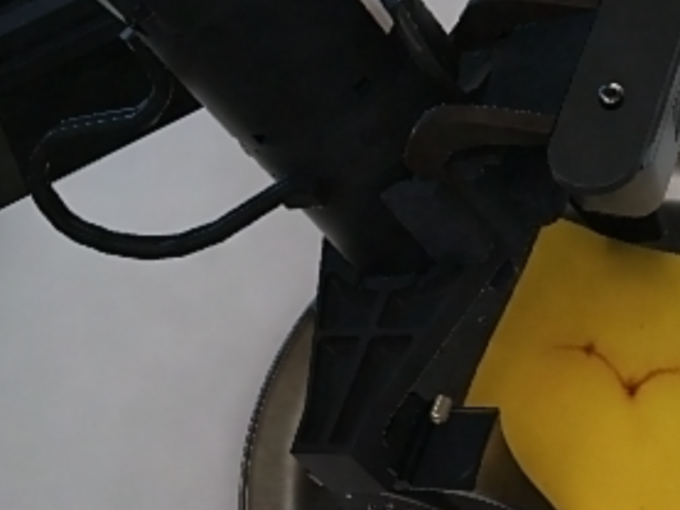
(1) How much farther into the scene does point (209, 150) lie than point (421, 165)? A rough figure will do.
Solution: approximately 0.26 m
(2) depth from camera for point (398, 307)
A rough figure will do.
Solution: approximately 0.49 m
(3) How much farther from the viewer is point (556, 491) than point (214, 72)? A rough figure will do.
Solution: approximately 0.09 m
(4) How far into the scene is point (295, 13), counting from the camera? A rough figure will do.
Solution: approximately 0.43 m
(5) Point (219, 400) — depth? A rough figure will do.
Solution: approximately 0.64 m
